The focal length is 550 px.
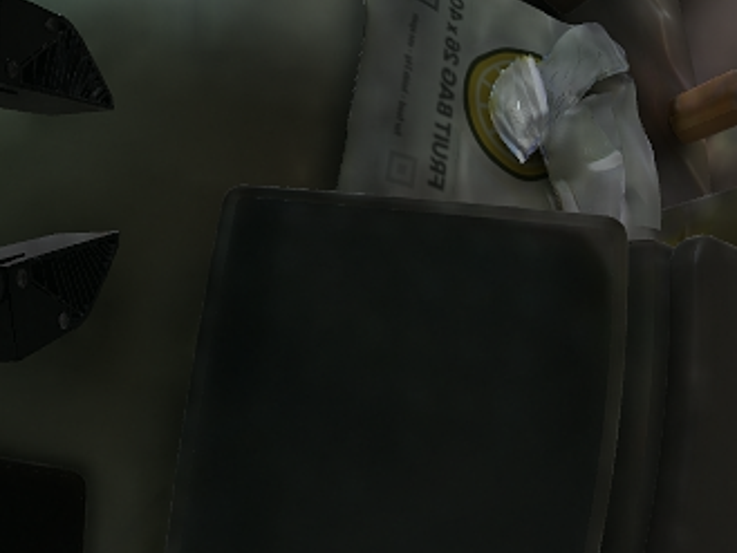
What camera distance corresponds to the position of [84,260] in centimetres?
15.2

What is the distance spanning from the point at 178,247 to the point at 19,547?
0.167 meters

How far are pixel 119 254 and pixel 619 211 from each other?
0.286 metres

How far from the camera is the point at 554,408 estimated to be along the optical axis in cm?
17.1

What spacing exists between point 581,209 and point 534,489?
20.2 cm

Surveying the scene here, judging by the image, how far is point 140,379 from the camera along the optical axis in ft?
0.799

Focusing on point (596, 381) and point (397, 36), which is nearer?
point (596, 381)

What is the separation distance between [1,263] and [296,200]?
105 mm

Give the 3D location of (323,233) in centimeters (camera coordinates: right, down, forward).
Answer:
(-1.5, -1.5, 18.9)

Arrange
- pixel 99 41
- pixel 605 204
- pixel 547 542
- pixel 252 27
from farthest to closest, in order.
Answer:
pixel 605 204, pixel 252 27, pixel 99 41, pixel 547 542

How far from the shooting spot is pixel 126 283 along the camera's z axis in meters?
0.246

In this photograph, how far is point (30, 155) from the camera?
22.9 centimetres

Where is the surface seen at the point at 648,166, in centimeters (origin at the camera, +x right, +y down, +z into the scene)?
(19.9, -7.2, 35.2)

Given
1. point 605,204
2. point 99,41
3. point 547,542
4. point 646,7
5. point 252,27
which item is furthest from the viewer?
point 646,7

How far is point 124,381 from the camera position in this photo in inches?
9.45

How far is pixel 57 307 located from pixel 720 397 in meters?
0.221

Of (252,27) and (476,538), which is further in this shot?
(252,27)

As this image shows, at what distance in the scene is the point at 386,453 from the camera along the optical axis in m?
0.173

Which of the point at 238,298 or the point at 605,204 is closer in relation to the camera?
the point at 238,298

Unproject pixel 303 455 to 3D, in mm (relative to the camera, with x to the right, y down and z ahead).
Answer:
(-20, 59, 175)

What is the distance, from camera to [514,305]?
0.179 metres

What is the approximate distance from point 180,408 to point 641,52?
1.640 feet

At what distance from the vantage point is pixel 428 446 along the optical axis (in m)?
0.172
